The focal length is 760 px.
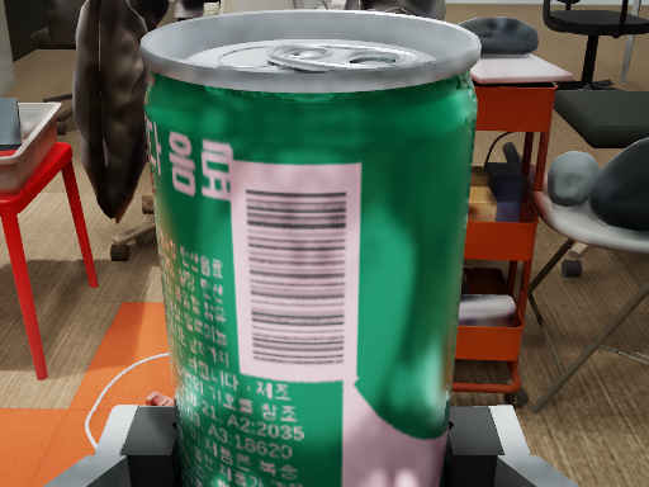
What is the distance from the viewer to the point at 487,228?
1563mm

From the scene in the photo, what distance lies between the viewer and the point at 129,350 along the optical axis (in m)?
1.977

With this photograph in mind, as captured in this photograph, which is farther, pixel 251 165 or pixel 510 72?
pixel 510 72

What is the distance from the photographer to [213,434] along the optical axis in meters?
0.124

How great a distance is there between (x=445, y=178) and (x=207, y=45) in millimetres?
51

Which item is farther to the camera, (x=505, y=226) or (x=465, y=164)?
(x=505, y=226)

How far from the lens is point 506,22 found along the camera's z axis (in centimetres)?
155.6

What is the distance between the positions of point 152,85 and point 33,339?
1845 millimetres

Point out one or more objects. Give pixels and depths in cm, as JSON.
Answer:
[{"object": "green can", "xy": [302, 324], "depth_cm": 10.9}]

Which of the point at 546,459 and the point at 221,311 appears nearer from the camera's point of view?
the point at 221,311

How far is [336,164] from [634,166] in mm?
1626

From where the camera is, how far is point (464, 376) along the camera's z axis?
6.191ft

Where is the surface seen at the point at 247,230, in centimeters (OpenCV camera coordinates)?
(-1.1, -0.2, 10.4)

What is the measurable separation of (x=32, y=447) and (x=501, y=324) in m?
1.059

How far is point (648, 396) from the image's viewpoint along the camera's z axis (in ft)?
5.965

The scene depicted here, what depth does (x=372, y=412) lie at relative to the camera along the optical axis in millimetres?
118

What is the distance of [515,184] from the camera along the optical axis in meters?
1.670

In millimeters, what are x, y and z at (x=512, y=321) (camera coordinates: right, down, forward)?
(419, 174, 1687)
